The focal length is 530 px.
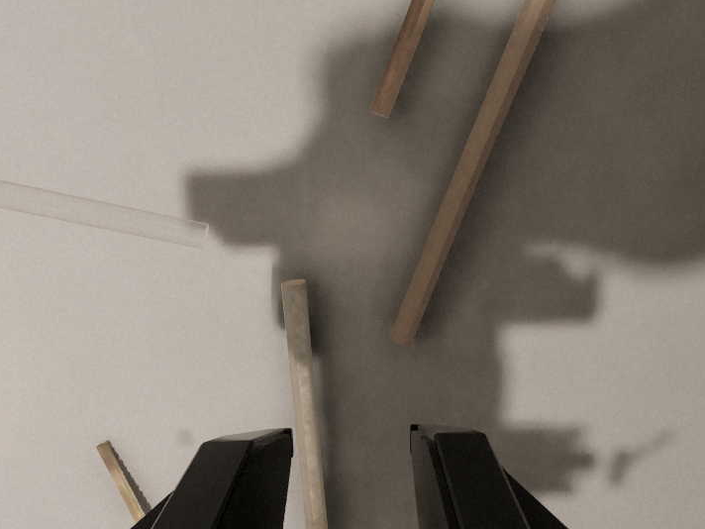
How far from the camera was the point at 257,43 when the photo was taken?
0.419 feet

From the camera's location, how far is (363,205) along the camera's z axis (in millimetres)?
137

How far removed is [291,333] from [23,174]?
79 millimetres

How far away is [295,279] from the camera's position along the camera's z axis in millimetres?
141

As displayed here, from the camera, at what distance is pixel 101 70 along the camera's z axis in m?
0.130

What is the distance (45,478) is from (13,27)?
0.124 m

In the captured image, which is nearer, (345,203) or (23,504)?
(345,203)

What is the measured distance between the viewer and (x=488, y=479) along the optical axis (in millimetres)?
62

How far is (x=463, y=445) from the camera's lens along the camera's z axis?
7.0 cm

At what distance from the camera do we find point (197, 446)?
0.153 meters

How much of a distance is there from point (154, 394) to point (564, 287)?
117 millimetres

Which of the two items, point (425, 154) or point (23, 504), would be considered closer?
point (425, 154)

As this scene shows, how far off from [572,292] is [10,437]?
0.164 metres

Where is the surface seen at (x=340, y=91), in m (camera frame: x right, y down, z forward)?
(-0.003, -0.042, 0.130)

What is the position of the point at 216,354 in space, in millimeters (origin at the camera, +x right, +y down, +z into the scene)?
(-38, 25, 147)

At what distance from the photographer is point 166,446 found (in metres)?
0.154

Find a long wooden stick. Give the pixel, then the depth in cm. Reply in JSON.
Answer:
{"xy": [118, 479], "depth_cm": 15.2}
